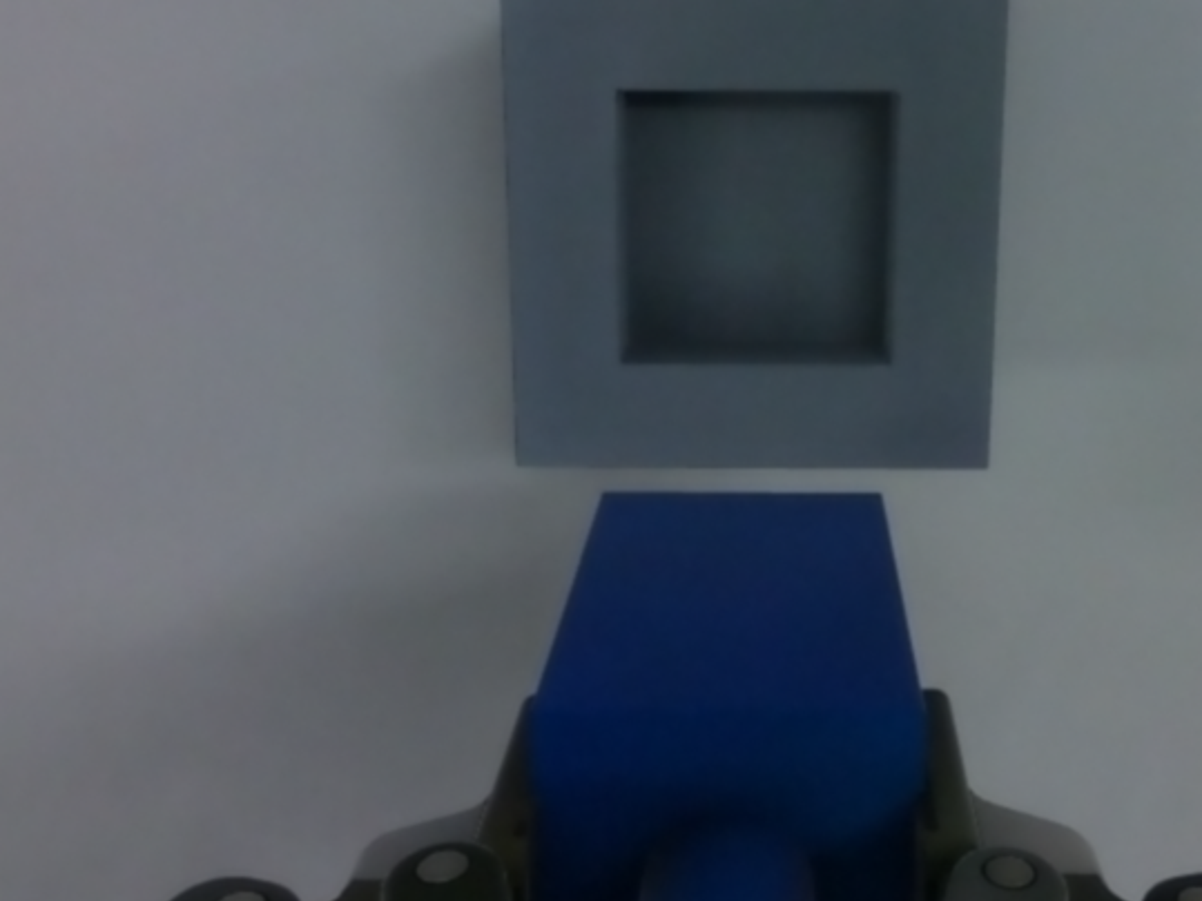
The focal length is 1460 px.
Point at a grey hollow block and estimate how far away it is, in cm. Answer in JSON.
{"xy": [786, 288], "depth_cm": 28.8}
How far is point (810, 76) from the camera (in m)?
0.262
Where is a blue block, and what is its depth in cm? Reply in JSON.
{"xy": [766, 688], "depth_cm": 16.8}
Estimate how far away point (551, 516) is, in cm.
36.6
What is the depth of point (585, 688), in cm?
16.8
